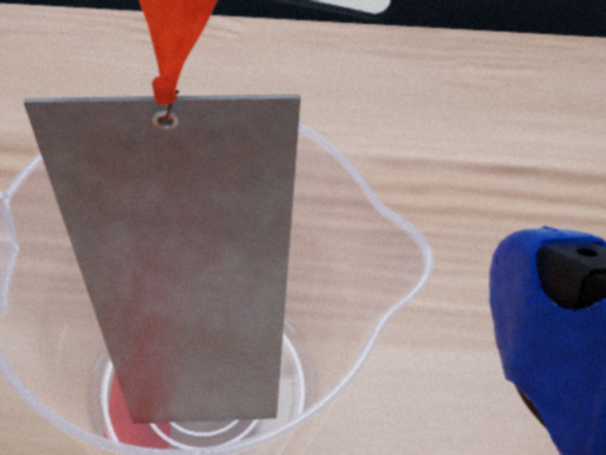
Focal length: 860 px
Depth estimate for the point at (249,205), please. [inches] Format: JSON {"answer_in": 6.3}
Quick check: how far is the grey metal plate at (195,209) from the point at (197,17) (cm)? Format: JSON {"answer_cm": 4.4}
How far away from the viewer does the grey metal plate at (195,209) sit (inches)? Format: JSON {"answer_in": 6.3}
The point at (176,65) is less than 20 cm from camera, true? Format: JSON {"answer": true}
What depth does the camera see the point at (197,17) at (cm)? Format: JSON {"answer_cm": 12.5}
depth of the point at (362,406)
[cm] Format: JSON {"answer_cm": 26.7}
